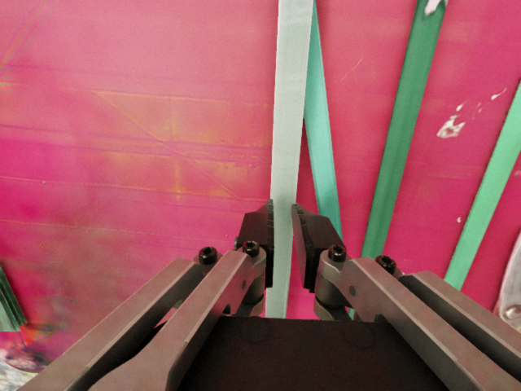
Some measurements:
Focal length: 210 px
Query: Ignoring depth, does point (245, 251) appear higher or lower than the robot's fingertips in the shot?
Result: Point (245, 251) is lower in the shot.
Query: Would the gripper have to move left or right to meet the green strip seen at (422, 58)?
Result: Pretty sure it's right.
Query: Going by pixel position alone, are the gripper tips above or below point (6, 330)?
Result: In the frame, the gripper tips are above point (6, 330).
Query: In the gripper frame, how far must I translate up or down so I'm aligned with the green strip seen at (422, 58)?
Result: You need 8.7 centimetres up.
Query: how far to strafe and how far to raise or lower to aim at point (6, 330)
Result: Jog 26.7 centimetres left and 14.6 centimetres down.
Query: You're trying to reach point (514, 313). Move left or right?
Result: Point (514, 313)? right.
